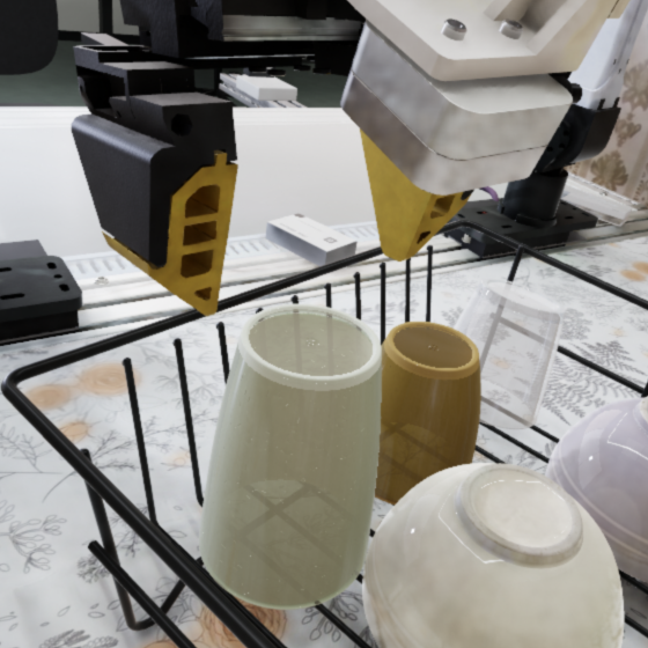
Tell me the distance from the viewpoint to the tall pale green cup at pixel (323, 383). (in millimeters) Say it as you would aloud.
two hundred forty-four millimetres
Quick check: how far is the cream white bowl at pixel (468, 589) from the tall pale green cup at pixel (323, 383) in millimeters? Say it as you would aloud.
ninety-six millimetres
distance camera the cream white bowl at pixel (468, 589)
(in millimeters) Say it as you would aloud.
two hundred fifty millimetres
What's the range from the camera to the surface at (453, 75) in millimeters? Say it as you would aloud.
one hundred forty-two millimetres
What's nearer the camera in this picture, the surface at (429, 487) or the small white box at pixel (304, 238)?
the surface at (429, 487)
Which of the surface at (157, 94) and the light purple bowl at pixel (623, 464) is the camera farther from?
the light purple bowl at pixel (623, 464)
